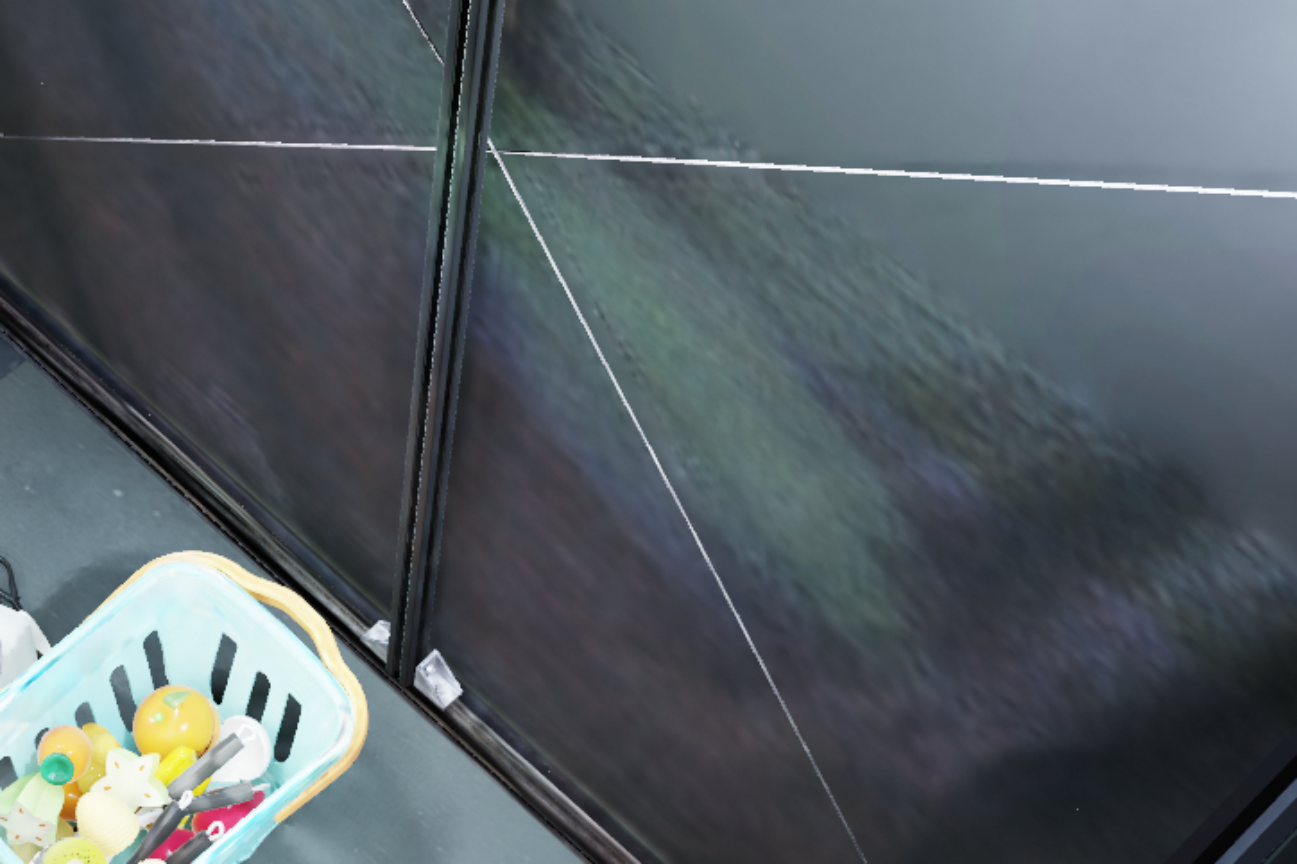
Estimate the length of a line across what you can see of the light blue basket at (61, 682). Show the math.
True span ≈ 18.8 cm
Edge pixels: (55, 646), (241, 862)
Span in the image = √((241 − 55)² + (862 − 646)²) = 285 px
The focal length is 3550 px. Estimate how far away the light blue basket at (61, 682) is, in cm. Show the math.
Depth = focal length × true span / span in the image = 3550 × 18.8 / 285 = 234.2 cm
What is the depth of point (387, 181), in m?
2.007
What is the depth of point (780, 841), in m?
2.202
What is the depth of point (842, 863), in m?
2.155
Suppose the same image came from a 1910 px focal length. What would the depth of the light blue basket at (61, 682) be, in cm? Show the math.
Depth = focal length × true span / span in the image = 1910 × 18.8 / 285 = 126.0 cm
